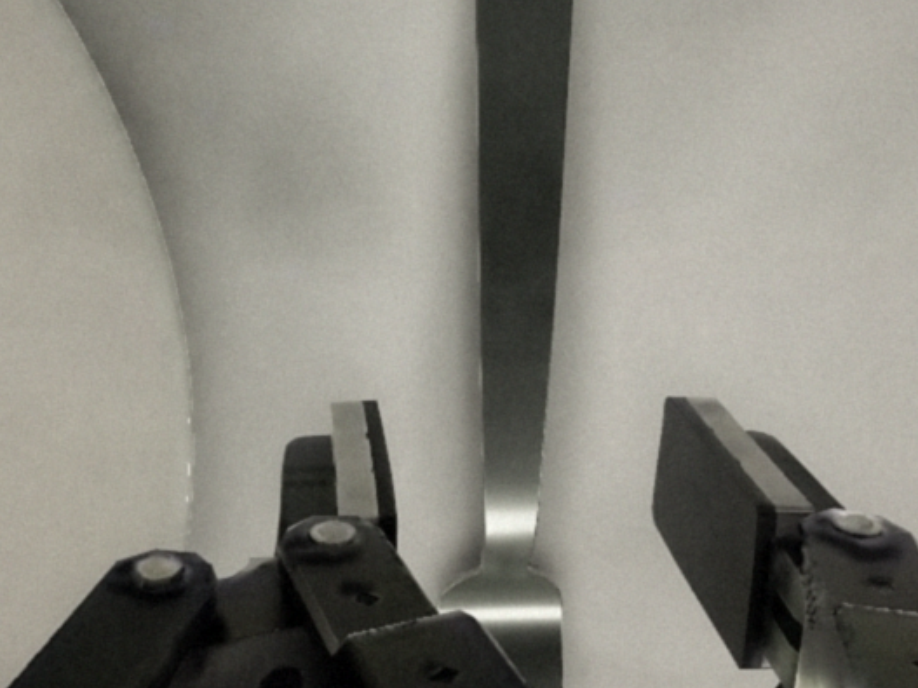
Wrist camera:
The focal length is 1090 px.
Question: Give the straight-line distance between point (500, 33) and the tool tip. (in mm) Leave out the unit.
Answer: 67

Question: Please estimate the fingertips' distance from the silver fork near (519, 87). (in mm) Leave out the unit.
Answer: 59

